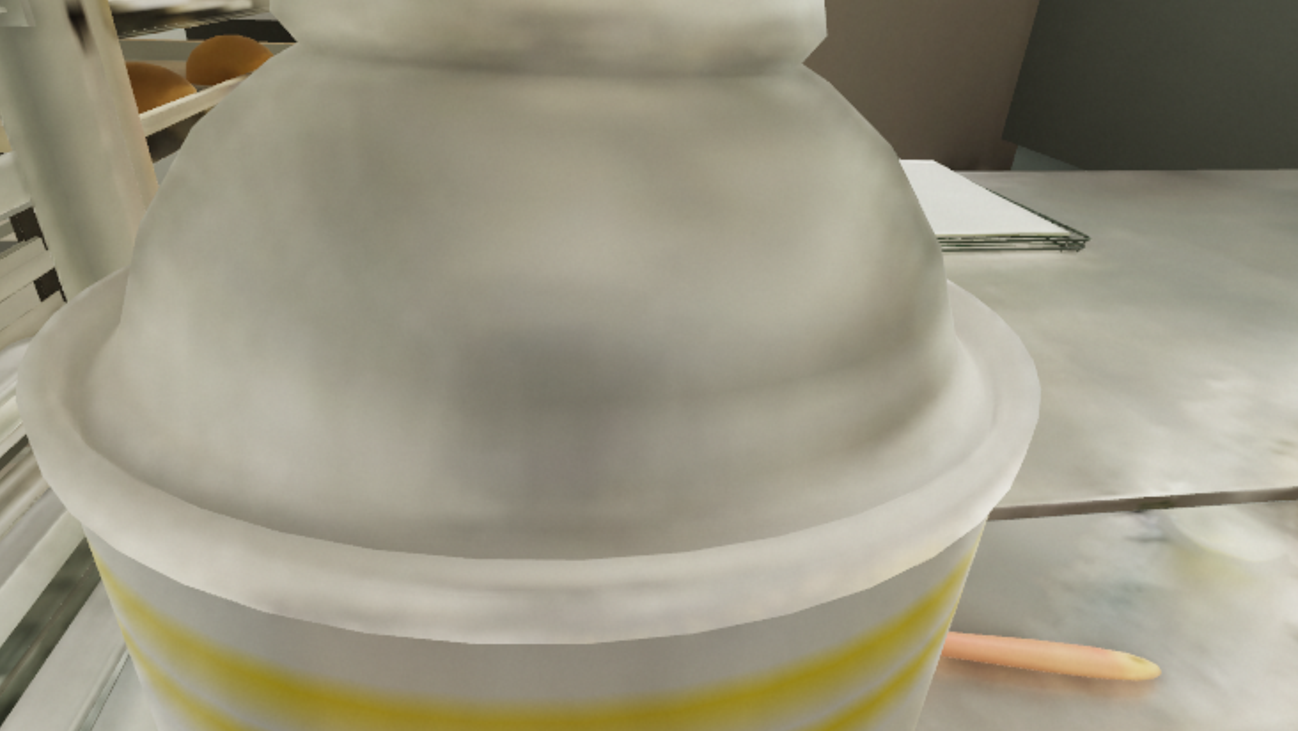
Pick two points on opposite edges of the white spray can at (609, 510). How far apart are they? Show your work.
Real size: about 4.2 cm
Edges: (67, 510), (991, 510)
Size in pixels = 991 - 67 = 924 px
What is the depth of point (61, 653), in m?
0.437
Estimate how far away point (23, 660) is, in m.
1.014
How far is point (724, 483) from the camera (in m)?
0.034
